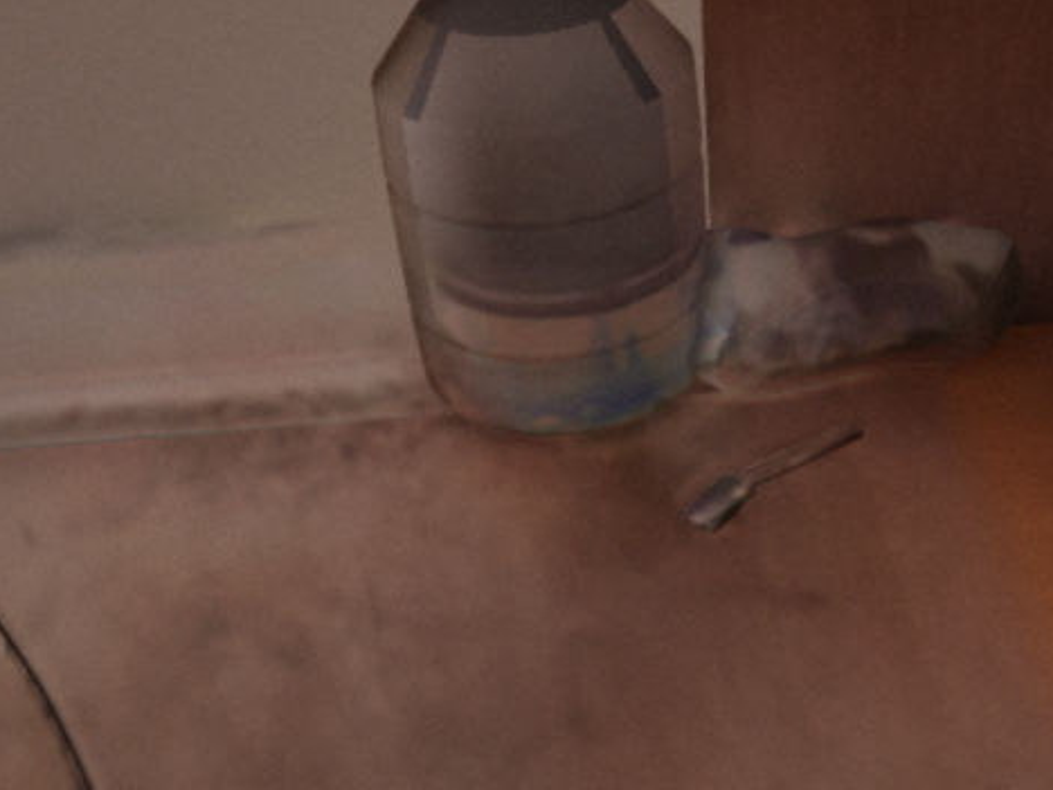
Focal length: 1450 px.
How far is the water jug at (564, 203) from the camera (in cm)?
111.9
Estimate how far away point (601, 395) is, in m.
1.141
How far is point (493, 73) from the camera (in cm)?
101.3
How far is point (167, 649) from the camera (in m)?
0.994
